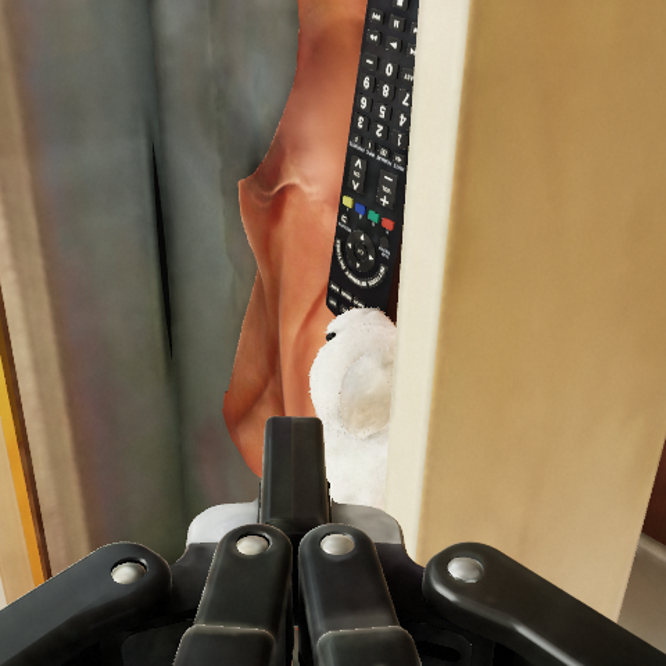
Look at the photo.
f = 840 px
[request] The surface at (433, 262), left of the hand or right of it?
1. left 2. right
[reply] 2. right
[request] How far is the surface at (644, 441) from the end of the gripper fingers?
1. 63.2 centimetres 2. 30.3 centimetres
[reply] 2. 30.3 centimetres
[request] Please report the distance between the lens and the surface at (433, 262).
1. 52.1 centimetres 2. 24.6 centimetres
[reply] 2. 24.6 centimetres
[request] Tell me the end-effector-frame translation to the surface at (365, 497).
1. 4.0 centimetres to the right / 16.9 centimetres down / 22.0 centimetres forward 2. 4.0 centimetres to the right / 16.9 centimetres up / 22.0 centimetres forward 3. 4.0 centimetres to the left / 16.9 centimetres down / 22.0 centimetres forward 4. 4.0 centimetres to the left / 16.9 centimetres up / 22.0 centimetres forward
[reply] 1. 4.0 centimetres to the right / 16.9 centimetres down / 22.0 centimetres forward
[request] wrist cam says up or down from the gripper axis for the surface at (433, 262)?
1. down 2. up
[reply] 2. up
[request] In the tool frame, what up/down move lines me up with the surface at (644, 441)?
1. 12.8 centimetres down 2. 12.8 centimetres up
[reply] 1. 12.8 centimetres down
